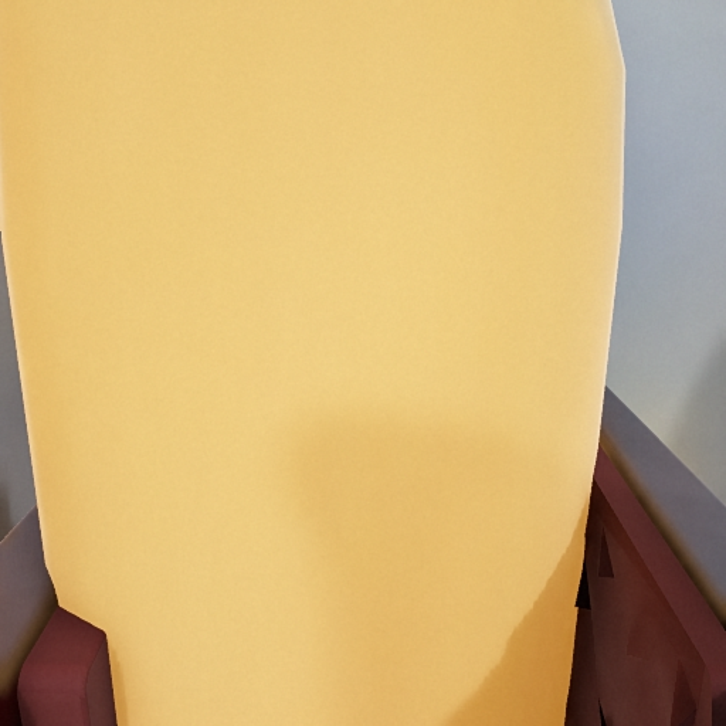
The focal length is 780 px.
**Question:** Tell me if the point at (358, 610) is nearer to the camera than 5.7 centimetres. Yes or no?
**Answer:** Yes.

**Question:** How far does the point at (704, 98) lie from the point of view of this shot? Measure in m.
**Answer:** About 0.114 metres.

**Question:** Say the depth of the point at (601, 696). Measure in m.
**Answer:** About 0.050 metres.

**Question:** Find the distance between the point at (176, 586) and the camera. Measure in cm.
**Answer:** About 3.7 centimetres.

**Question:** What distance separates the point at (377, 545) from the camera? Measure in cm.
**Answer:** About 3.8 centimetres.

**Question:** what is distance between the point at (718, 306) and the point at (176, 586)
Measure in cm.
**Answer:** About 11.2 centimetres.

